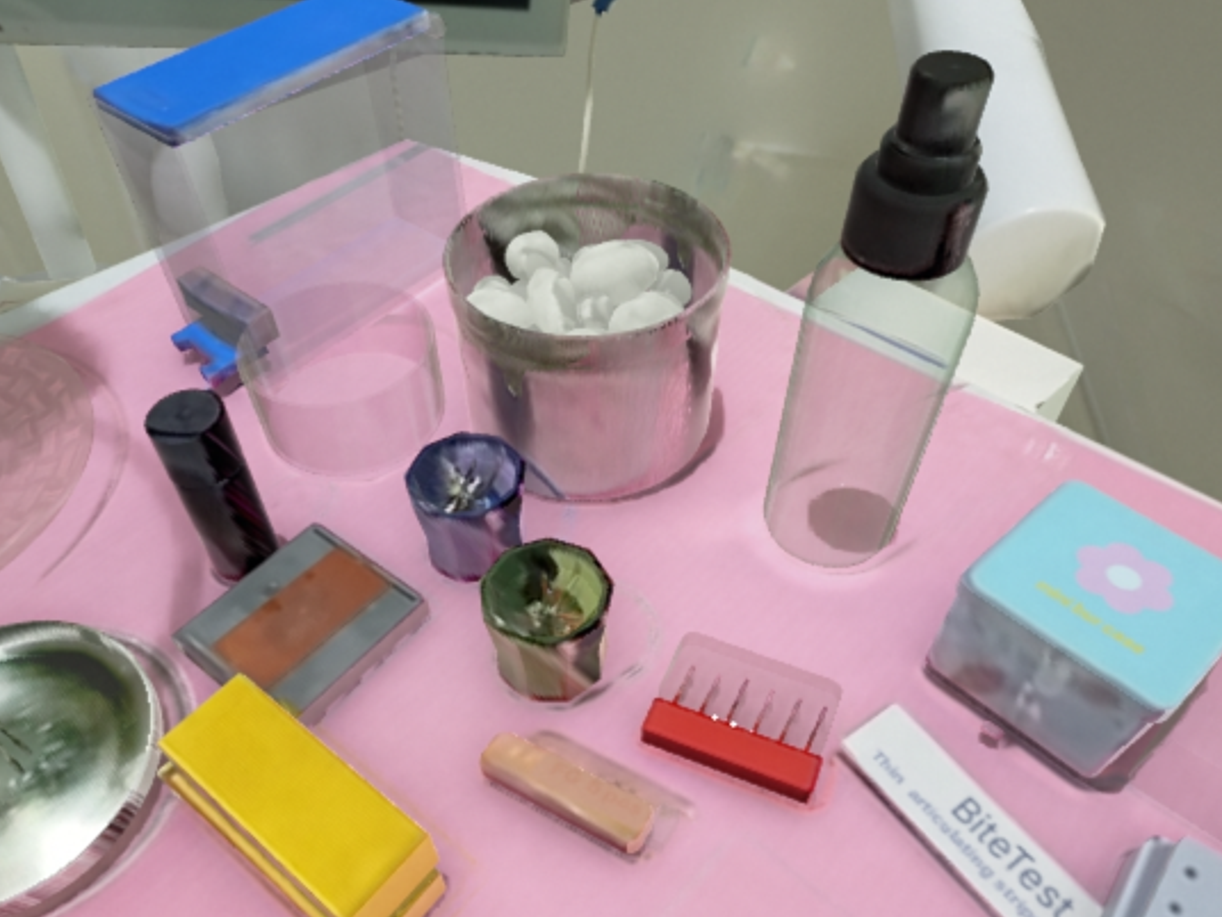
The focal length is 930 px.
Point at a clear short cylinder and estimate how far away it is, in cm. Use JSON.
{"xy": [347, 382], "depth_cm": 29.9}
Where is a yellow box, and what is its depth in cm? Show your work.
Pixel: (213, 758)
Edges: (255, 868), (350, 766)
Apparent size = √((350 - 255)² + (868 - 766)²) = 139 px
Real size ≈ 3.0 cm
Depth = focal length · real size / apparent size = 930 · 3.0 / 139 = 20.1 cm
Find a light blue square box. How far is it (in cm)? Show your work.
Pixel: (1102, 610)
Edges: (1014, 725), (1159, 525)
Apparent size = √((1159 - 1014)² + (725 - 525)²) = 247 px
Real size ≈ 5.5 cm
Depth = focal length · real size / apparent size = 930 · 5.5 / 247 = 20.7 cm
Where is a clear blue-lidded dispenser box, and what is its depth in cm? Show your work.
Pixel: (324, 190)
Edges: (150, 239), (450, 106)
Apparent size = √((450 - 150)² + (239 - 106)²) = 328 px
Real size ≈ 10.2 cm
Depth = focal length · real size / apparent size = 930 · 10.2 / 328 = 28.9 cm
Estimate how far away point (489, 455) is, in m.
0.25
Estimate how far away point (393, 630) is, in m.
0.23
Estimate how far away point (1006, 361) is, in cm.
32.0
